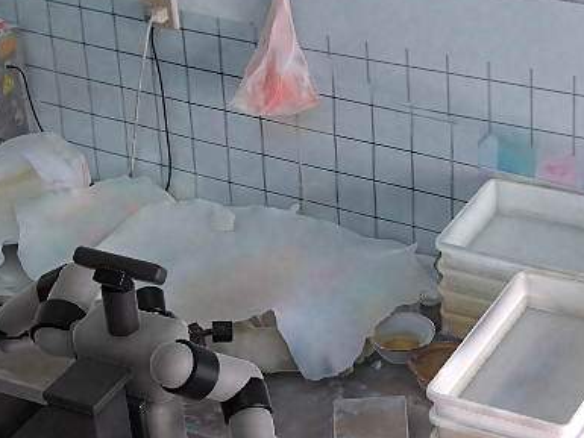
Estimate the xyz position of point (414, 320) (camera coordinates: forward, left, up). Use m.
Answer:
(4.048, -0.268, -0.222)

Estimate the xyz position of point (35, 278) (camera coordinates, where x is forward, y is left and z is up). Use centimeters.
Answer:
(427.3, 58.9, -13.6)

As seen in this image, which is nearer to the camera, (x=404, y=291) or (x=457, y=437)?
(x=457, y=437)

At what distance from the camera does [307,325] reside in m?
3.957

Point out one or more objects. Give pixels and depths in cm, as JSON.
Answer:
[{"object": "hanging pink plastic bag", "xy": [281, 58], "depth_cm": 420.7}, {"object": "digital kitchen scale", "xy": [378, 437], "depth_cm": 373.2}]

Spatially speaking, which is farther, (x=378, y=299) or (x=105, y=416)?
(x=378, y=299)

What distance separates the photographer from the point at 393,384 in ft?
12.962

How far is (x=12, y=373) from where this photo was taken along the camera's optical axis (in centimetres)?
408.8

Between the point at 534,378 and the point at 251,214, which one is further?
the point at 251,214

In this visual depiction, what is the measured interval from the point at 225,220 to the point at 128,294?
113.8cm

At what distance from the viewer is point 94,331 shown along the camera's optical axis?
10.886ft

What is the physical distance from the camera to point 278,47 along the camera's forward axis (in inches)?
165.77

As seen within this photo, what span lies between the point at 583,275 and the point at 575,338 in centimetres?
14.1

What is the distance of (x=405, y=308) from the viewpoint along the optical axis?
4.128m

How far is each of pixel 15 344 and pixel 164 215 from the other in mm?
885

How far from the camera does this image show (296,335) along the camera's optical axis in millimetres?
3942

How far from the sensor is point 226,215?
172.40 inches

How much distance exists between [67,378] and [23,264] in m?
1.094
